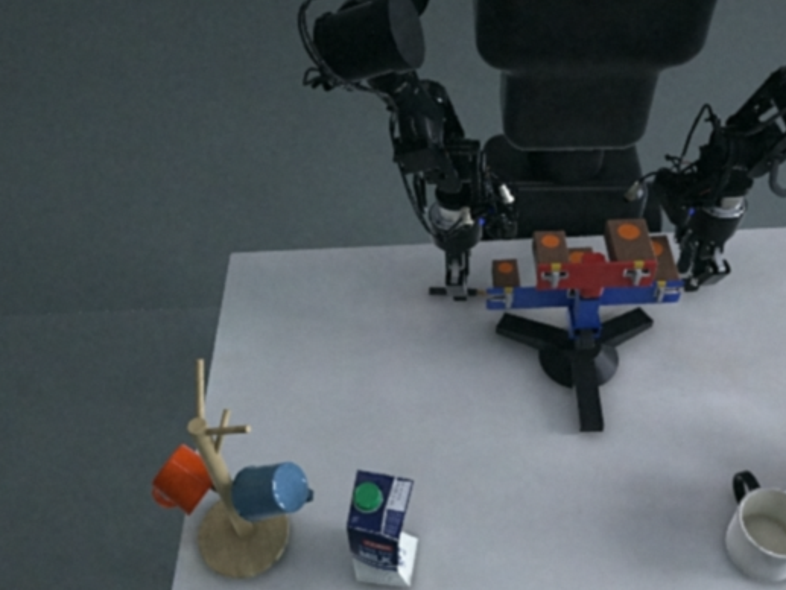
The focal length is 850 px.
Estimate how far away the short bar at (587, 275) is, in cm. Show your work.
Physical span ≈ 14.8 cm
Endpoints: (537, 275), (653, 275)
Apparent span = 653 − 537 = 116 px
Distance = focal length × physical span / apparent span = 850 × 14.8 / 116 = 108.4 cm
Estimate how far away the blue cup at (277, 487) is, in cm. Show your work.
Physical span ≈ 8.9 cm
Endpoints: (231, 498), (306, 481)
Apparent span = √((306 − 231)² + (498 − 481)²) = 77 px
Distance = focal length × physical span / apparent span = 850 × 8.9 / 77 = 98.2 cm
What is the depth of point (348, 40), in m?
0.921
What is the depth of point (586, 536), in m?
1.073
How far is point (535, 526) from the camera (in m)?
1.085
